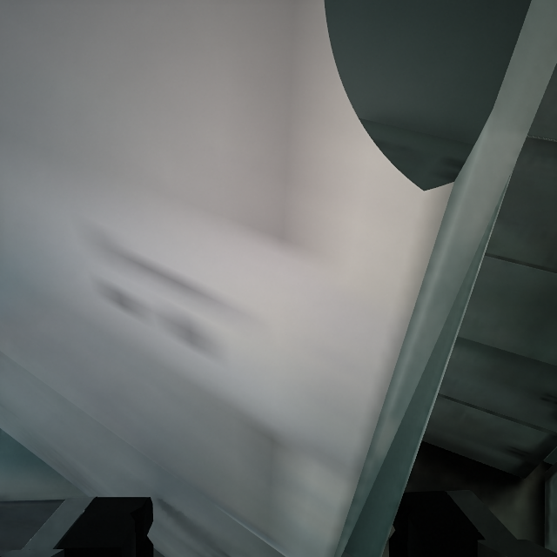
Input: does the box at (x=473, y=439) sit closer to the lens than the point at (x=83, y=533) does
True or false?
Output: false
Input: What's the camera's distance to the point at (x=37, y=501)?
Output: 13.1 centimetres
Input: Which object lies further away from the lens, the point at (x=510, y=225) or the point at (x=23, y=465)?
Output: the point at (x=510, y=225)
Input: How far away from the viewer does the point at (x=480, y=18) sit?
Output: 12.4 centimetres
